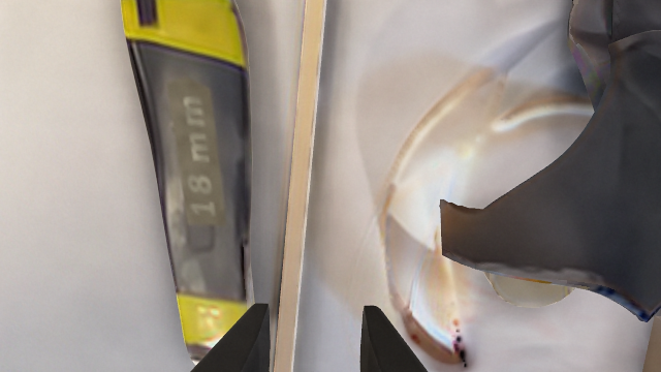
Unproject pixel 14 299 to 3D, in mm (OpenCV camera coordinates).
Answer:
(-124, 44, 219)

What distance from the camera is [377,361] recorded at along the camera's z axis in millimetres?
85

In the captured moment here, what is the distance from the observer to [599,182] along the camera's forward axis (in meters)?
0.158

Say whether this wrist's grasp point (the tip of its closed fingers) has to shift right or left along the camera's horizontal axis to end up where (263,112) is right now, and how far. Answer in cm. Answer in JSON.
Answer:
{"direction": "left", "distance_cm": 2.2}

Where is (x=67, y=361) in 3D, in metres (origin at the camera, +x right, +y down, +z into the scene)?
(-0.105, 0.070, 0.222)

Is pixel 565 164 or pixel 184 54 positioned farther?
pixel 184 54

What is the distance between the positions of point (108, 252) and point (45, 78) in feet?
0.229

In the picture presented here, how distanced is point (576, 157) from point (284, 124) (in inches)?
4.01

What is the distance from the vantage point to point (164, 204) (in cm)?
19.3

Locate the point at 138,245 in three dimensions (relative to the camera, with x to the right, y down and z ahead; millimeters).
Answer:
(-74, 23, 216)

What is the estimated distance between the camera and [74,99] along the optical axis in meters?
0.209

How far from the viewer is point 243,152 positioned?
0.194 meters

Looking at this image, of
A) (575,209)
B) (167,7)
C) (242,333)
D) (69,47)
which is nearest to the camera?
(242,333)

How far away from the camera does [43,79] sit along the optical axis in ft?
0.682

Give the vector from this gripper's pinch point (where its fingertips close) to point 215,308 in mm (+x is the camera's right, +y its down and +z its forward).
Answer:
(-38, 14, 82)

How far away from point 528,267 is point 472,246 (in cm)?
1.8

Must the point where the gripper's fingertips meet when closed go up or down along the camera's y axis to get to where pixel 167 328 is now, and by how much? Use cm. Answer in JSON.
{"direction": "down", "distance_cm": 2.7}

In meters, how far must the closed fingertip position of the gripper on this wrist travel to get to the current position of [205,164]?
0.093

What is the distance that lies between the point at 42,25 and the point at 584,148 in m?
0.191

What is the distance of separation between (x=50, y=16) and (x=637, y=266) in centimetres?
21.1

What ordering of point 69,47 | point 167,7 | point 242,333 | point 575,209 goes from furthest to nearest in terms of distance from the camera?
point 69,47 > point 167,7 > point 575,209 > point 242,333

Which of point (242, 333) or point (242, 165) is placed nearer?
point (242, 333)

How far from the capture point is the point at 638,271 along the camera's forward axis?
0.490 feet

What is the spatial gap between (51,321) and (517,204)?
0.594 ft

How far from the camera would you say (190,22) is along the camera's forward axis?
185 mm

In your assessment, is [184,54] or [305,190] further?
[305,190]

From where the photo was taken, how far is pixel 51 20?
20.5 centimetres
